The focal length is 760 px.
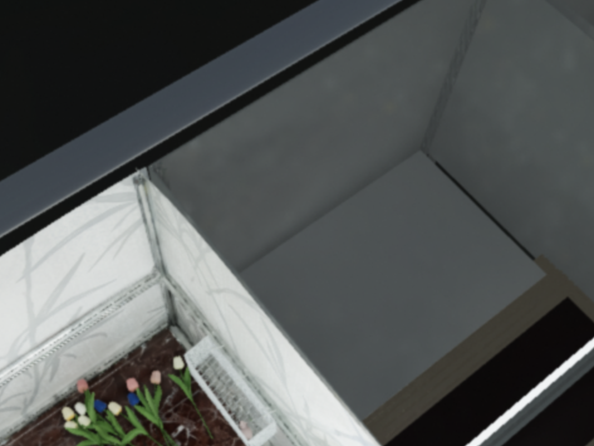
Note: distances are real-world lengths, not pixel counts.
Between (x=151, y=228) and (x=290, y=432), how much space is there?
28.22 inches

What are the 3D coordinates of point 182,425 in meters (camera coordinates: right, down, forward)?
(-0.389, 0.689, 2.524)

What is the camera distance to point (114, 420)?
2.486m

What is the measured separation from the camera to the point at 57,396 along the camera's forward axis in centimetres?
256.3

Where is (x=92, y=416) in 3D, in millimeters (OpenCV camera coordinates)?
(-685, 648, 2468)

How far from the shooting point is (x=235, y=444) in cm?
250.4

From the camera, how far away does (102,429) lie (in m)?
2.471

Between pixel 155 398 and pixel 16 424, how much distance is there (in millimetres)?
480

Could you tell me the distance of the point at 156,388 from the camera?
2.579 m

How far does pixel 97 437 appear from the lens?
2.464 m

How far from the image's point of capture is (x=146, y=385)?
2583mm

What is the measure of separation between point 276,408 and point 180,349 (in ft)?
1.922

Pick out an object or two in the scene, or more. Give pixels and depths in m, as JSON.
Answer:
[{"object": "mesh basket", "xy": [261, 436], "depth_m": 2.209}]

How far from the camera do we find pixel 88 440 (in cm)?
246.3

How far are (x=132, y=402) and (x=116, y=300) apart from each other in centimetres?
41.8
